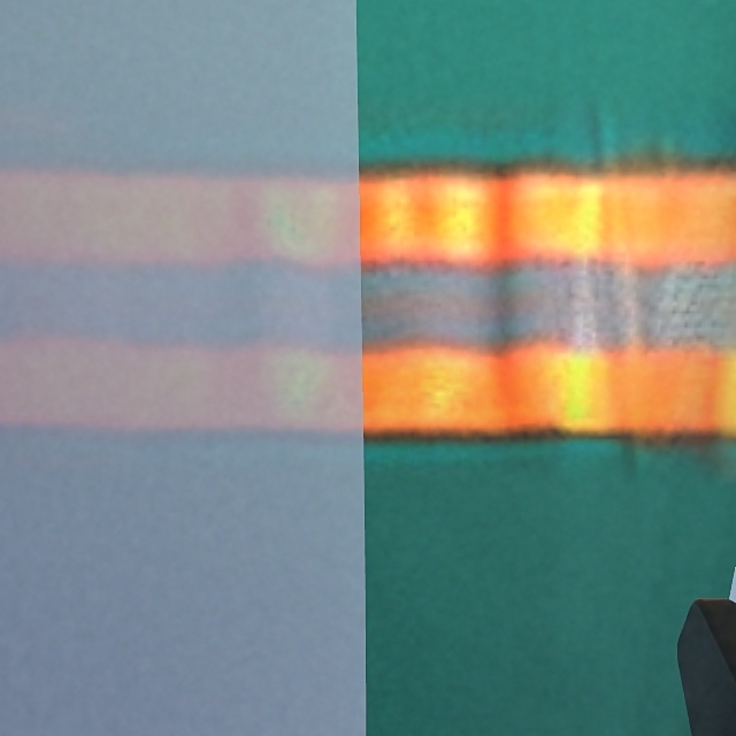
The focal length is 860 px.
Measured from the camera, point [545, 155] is 160mm away.
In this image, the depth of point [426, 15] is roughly 152mm.
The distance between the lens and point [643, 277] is 167mm.
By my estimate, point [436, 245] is 165mm from the camera.
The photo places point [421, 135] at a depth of 159mm.
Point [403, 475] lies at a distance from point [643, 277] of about 63mm.
